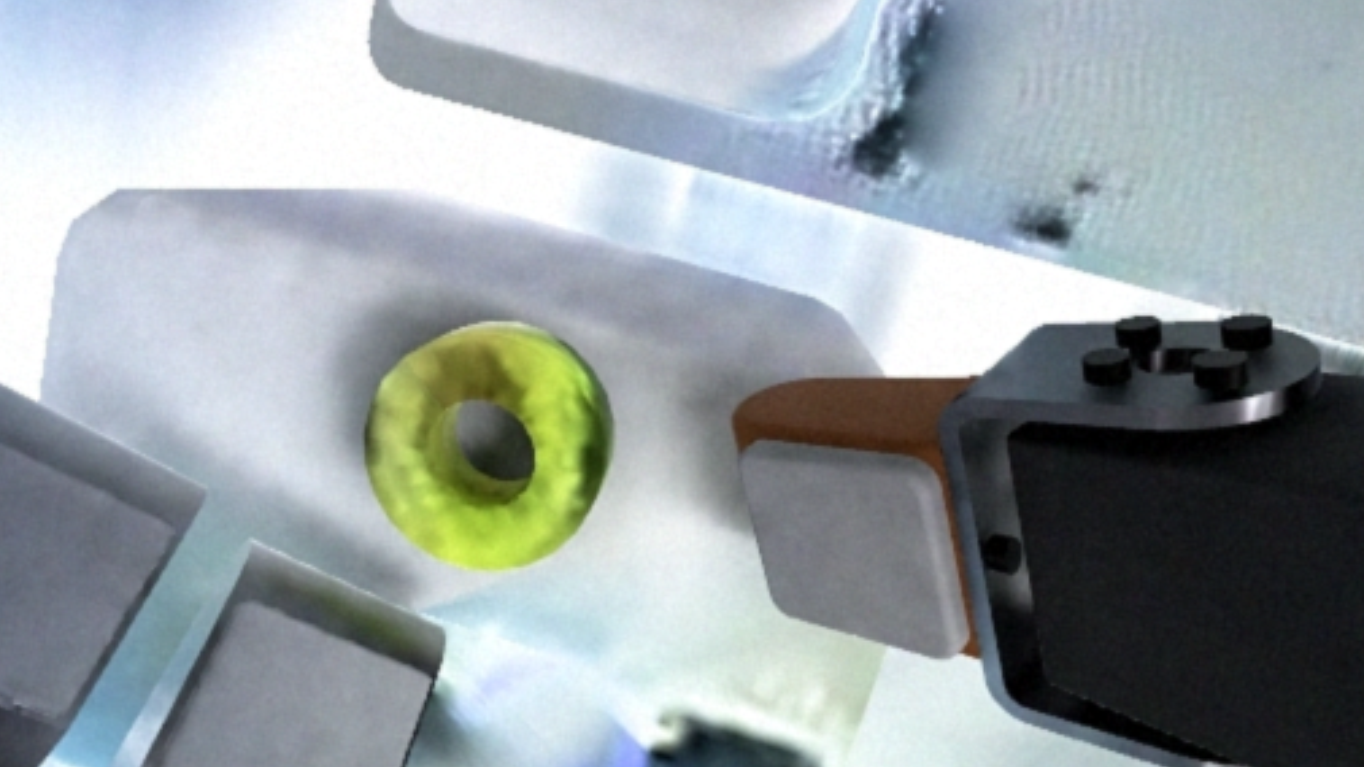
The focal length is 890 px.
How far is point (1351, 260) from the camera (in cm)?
22.0
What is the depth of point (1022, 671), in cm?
9.4
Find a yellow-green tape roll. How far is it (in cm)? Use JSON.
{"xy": [484, 530], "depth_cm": 11.7}
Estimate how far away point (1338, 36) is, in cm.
21.2
